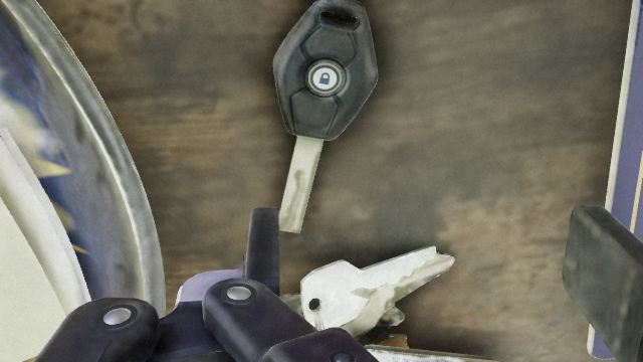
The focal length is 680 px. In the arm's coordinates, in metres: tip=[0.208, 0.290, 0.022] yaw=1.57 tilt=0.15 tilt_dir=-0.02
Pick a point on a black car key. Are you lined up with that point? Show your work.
Black car key: at (337, 52)
Where the gripper would land: (385, 110)
Offset right in the picture ≈ -0.018 m
Offset up in the picture ≈ 0.024 m
Picture right, in the arm's axes = (cos(yaw), sin(yaw)) = (cos(1.57), sin(1.57)) = (0.001, 1.000)
Picture up, in the arm's axes = (-sin(yaw), cos(yaw)) = (-1.000, 0.001)
Move = offset right × picture right + offset up × picture up = -0.018 × (0.001, 1.000) + 0.024 × (-1.000, 0.001) = (-0.024, -0.018) m
Target = tip + move = (0.208, 0.290) + (-0.024, -0.018) = (0.184, 0.272) m
Length of the move = √((-0.024)² + (-0.018)²) = 0.030 m
Lined up (within 0.02 m)? 0.030 ≥ 0.02, so no
